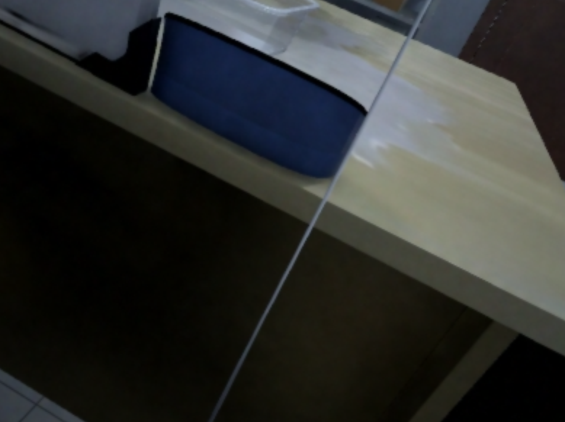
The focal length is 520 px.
**Question:** From where the camera sits, does the point at (286, 79) lie nearer than the point at (442, 139)? True or false?
**Answer:** true

**Question:** From where the camera sits, does the point at (109, 338) lie nearer than the whiteboard eraser at (233, 108)? True or false?
**Answer:** false

**Question:** From where the camera sits, does the point at (270, 196) lie nearer than the point at (160, 305)? True or false?
**Answer:** true

**Question:** From where the camera sits, does the point at (532, 358) lie nearer than the point at (79, 116)? True or false?
**Answer:** false

